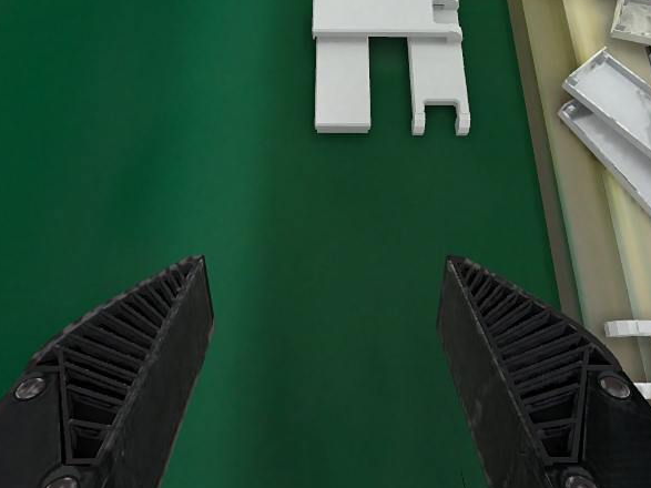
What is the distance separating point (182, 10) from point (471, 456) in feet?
1.206

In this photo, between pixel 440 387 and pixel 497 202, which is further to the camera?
pixel 497 202

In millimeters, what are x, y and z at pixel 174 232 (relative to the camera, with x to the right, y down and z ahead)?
(-96, -7, 267)

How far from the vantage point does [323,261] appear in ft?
0.850

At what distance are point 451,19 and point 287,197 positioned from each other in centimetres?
18.2

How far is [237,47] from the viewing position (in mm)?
315

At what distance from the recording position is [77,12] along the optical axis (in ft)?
1.075

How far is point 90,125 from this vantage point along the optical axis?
294 millimetres

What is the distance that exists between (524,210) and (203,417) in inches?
9.13

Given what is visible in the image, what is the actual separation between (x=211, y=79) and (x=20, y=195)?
15.0 centimetres

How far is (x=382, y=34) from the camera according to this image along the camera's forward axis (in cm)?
29.3

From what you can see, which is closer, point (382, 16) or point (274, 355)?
point (274, 355)

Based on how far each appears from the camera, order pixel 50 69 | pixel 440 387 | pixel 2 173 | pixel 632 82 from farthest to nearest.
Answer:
pixel 50 69 > pixel 2 173 > pixel 632 82 > pixel 440 387

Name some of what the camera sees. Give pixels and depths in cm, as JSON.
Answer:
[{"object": "cover", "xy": [335, 16], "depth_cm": 29.4}]

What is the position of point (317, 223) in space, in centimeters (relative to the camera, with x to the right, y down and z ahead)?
(-0.5, -1.3, 26.7)

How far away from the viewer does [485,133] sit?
0.287 m

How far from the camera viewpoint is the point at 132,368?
84 mm

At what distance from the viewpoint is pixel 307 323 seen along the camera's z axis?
0.247 m
